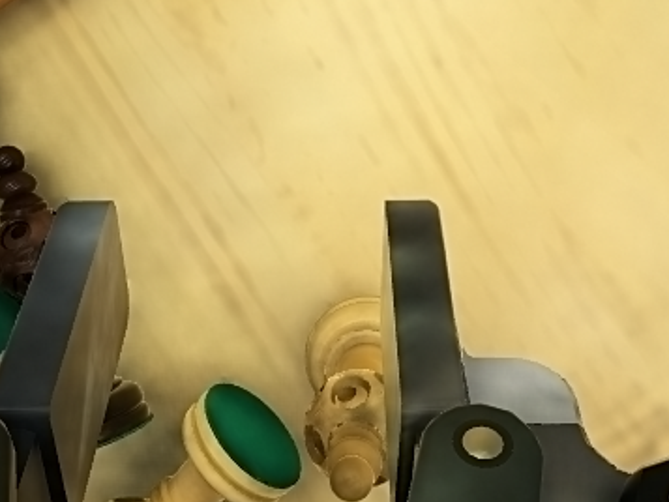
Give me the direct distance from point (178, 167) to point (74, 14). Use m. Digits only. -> 0.042
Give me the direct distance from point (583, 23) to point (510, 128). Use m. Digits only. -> 0.027
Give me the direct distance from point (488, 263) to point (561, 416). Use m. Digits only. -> 0.123
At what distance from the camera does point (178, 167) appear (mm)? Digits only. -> 229
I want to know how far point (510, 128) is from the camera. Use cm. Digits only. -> 22.1
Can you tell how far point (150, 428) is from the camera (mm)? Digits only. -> 243
